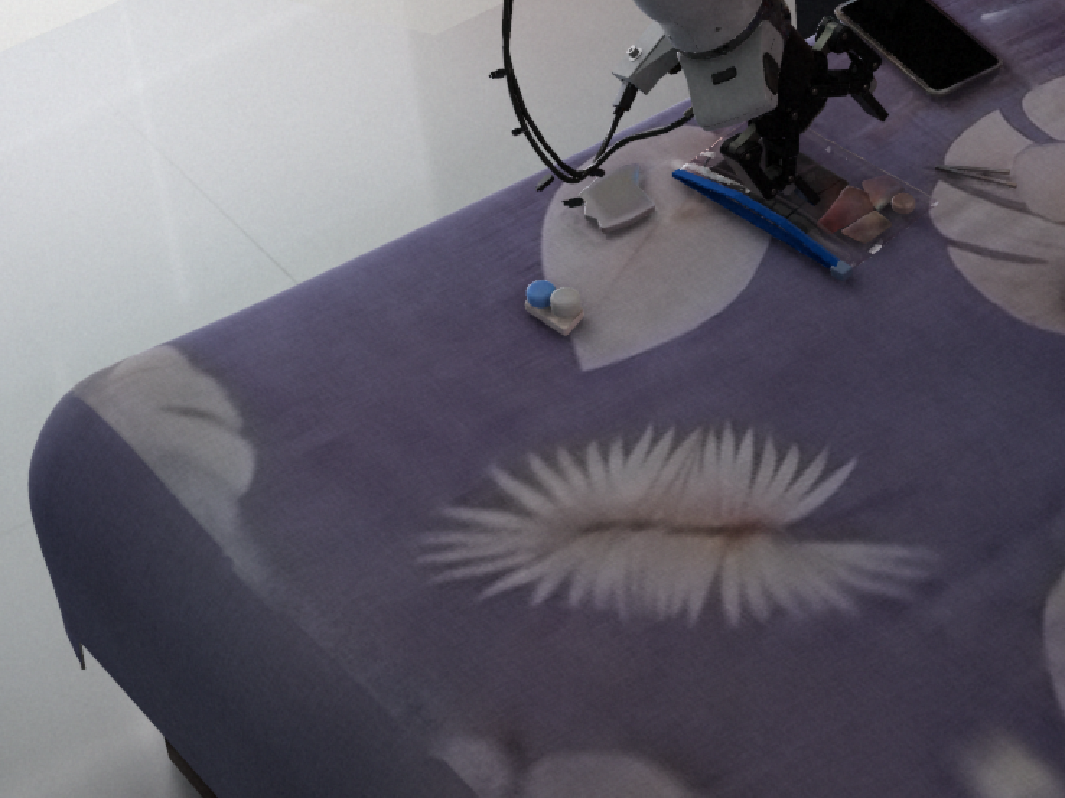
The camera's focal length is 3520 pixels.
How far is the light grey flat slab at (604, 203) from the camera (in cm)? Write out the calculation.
True size ≈ 5.4 cm
Endpoints: (584, 211), (641, 189)
Apparent size = √((641 − 584)² + (211 − 189)²) = 61 px
Distance from the camera = focal length × true size ÷ apparent size = 3520 × 5.4 ÷ 61 = 311.6 cm
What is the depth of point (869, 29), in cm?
311.3
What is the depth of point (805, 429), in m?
2.750
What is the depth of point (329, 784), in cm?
255.7
